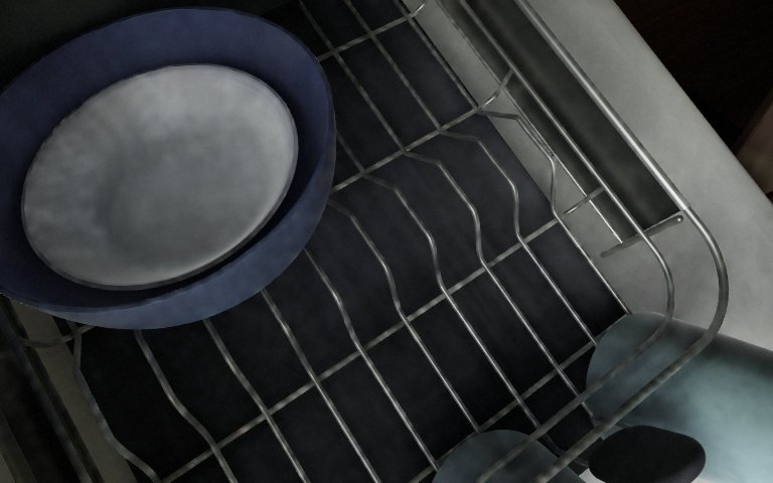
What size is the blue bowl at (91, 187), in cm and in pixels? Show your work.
Actual span ~ 13.6 cm
Opposite edges: (29, 242), (290, 111)
Span in the image = sqrt((290 - 29)**2 + (242 - 111)**2) = 292 px
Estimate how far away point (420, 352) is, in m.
0.330
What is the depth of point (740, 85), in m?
1.656
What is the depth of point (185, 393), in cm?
30.2
